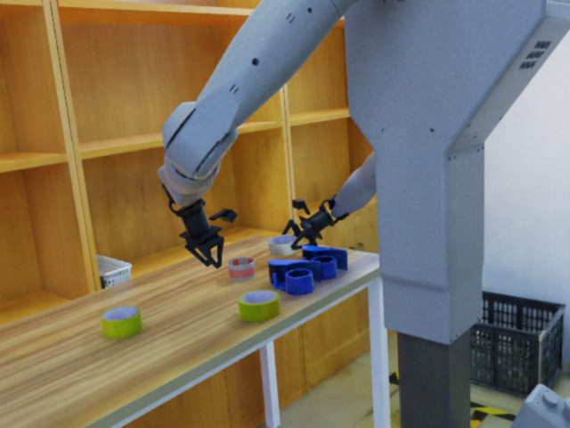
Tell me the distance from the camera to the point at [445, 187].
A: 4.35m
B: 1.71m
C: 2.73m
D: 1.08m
D

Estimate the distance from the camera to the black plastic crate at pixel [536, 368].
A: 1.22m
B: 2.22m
B

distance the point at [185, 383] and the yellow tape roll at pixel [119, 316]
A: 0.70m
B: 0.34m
B

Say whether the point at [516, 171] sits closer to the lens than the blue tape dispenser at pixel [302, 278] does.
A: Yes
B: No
B

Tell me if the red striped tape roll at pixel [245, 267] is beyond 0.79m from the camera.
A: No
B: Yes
B

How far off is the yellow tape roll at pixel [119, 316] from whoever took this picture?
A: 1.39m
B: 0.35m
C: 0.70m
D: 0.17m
A

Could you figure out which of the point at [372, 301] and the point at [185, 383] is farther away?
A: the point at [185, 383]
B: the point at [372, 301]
B

